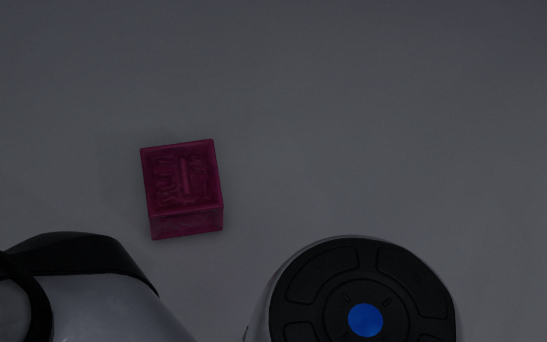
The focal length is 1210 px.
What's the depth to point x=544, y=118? 0.947 m
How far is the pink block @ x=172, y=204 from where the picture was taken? 0.858 m
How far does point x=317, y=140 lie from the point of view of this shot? 0.933 m
